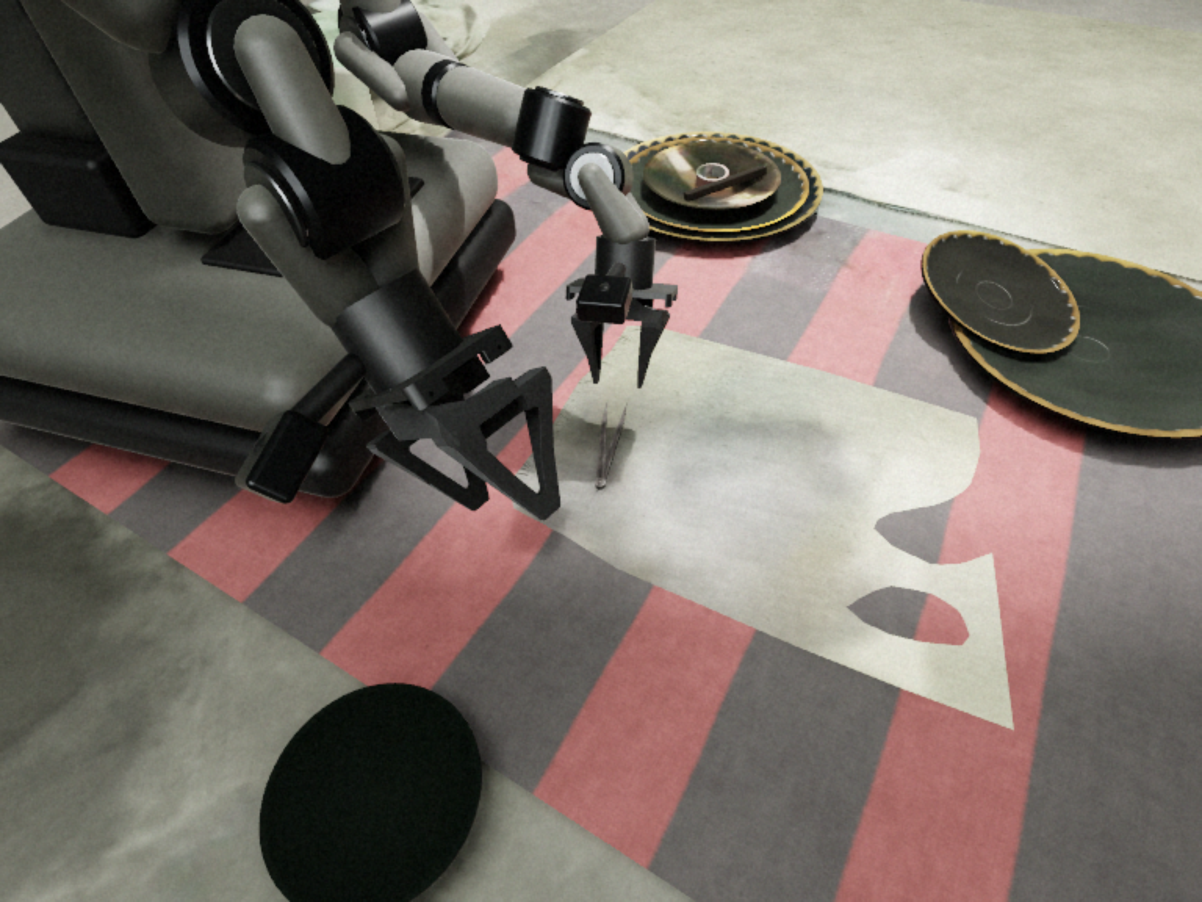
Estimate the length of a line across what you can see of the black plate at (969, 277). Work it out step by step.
Physical size ≈ 20.9 cm
Opposite edges: (928, 244), (1072, 341)
Size in the image = √((1072 - 928)² + (341 - 244)²) = 174 px
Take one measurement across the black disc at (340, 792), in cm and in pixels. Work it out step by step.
Physical size ≈ 16.0 cm
Opposite edges: (264, 792), (480, 792)
Size in the image = 480 - 264 = 216 px
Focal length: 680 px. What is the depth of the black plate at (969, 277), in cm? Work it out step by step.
Distance = focal length · physical size / size in the image = 680 · 20.9 / 174 = 81.7 cm
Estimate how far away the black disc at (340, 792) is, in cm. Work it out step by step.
Distance = focal length · physical size / size in the image = 680 · 16.0 / 216 = 50.4 cm
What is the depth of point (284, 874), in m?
0.471
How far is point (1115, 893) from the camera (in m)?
0.481
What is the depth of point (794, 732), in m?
0.558
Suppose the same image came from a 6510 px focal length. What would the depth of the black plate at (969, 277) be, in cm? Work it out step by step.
Distance = focal length · physical size / size in the image = 6510 · 20.9 / 174 = 781.9 cm
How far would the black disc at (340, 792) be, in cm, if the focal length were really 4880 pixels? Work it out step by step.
Distance = focal length · physical size / size in the image = 4880 · 16.0 / 216 = 361.5 cm
